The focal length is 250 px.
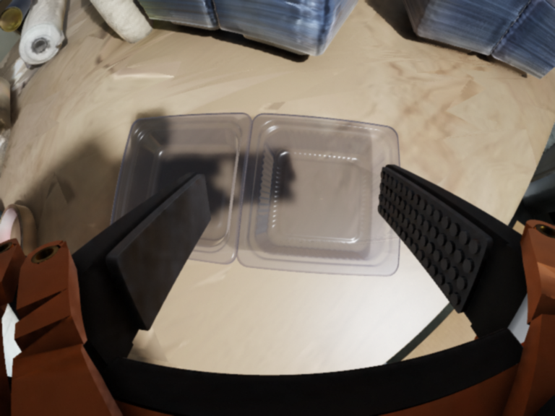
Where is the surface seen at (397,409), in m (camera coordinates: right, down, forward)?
(0.010, 0.017, 0.014)

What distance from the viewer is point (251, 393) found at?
0.018 meters

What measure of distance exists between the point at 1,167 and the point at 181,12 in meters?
0.371

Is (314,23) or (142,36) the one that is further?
(142,36)

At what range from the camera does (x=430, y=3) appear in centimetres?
14.7

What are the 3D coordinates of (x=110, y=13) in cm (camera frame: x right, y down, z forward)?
(-18.4, -21.5, 17.6)

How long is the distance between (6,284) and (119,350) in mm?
26

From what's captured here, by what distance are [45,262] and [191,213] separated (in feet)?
0.183

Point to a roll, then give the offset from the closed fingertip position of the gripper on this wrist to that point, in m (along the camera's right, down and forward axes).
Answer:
(50, 40), offset (-0.376, -0.261, 0.113)

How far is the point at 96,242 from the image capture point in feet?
0.143

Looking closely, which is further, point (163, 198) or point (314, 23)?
point (314, 23)

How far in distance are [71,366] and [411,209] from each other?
84 millimetres

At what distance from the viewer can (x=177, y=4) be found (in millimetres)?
169

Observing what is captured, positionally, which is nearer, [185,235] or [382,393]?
[382,393]

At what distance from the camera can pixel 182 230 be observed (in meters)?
0.073

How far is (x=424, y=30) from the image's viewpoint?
0.179m

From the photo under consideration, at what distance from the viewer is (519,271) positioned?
0.030 meters

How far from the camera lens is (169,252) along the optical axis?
0.063 m
